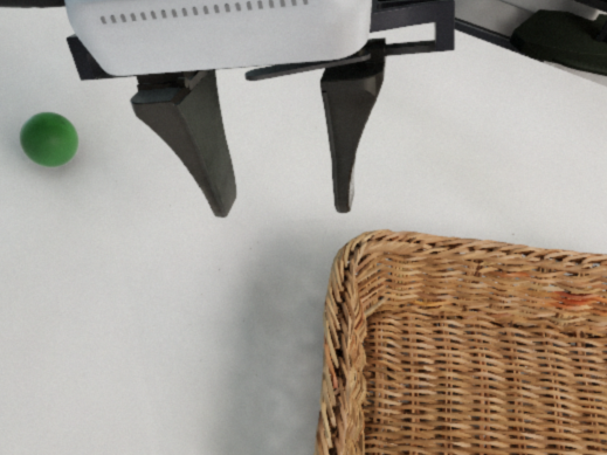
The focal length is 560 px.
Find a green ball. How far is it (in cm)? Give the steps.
Position in the image: (53, 133)
Endpoints: (49, 112), (49, 166)
Size in pixels = 166 − 112 = 54 px
Actual size ≈ 4.3 cm
Distance from the camera = focal length × actual size / size in pixels = 560 × 4.3 / 54 = 44.6 cm
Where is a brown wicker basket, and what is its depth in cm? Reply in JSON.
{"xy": [340, 452], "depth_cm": 28.9}
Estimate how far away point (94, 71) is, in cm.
25.2
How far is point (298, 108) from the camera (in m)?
0.522
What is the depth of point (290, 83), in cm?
53.9
